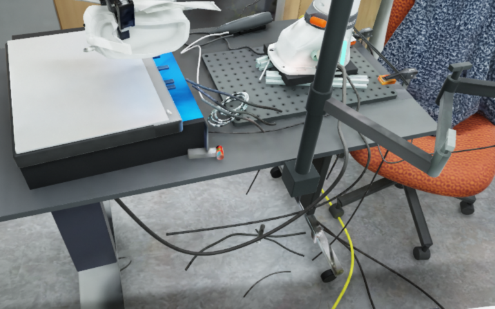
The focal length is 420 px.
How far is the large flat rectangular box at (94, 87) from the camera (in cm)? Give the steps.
Real span ≈ 29.5 cm
Opposite edges: (9, 105), (160, 75)
Span in the image = √((160 − 9)² + (105 − 75)²) = 154 px
Depth = focal length × real span / span in the image = 420 × 29.5 / 154 = 80.5 cm
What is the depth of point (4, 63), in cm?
109.7
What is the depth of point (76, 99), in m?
0.816
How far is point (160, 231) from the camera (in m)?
1.657
